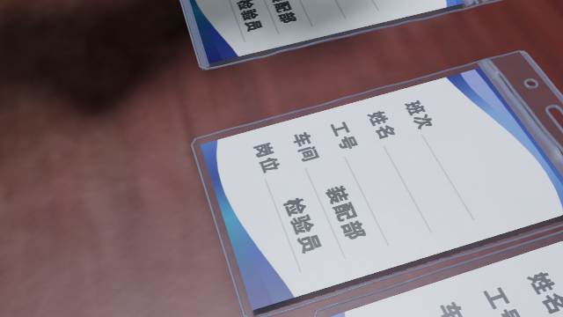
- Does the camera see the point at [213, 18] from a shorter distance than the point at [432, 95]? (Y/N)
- N.
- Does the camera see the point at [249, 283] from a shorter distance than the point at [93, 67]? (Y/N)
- Y.
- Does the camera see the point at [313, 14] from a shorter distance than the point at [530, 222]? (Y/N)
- N.
